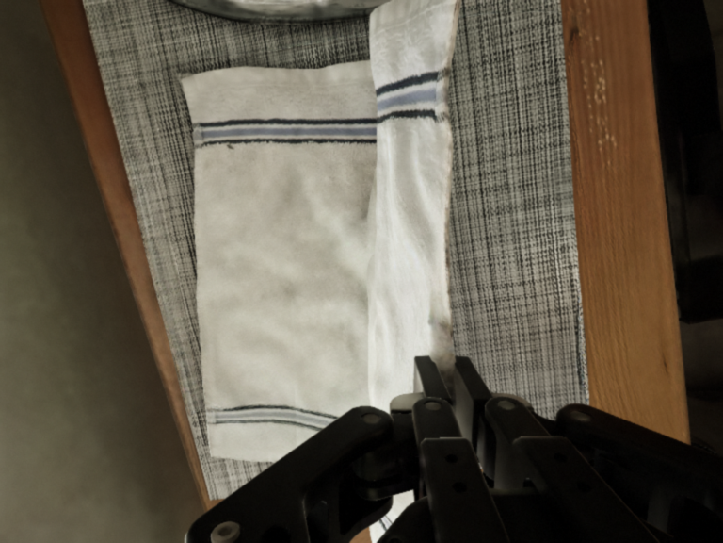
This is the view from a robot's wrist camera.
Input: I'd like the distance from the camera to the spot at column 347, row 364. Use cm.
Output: The spot at column 347, row 364 lies at roughly 33.7 centimeters from the camera.
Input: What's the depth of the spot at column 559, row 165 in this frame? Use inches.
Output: Along the camera's viewing axis, the spot at column 559, row 165 is 12.1 inches out.
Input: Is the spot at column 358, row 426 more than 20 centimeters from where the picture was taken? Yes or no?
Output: no
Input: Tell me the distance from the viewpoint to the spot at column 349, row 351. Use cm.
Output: Measured from the camera, the spot at column 349, row 351 is 33.5 centimeters away.
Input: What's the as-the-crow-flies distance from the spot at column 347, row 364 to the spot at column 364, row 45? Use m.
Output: The straight-line distance between the spot at column 347, row 364 and the spot at column 364, row 45 is 0.236 meters.
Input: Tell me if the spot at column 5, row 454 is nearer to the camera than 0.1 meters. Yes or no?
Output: no
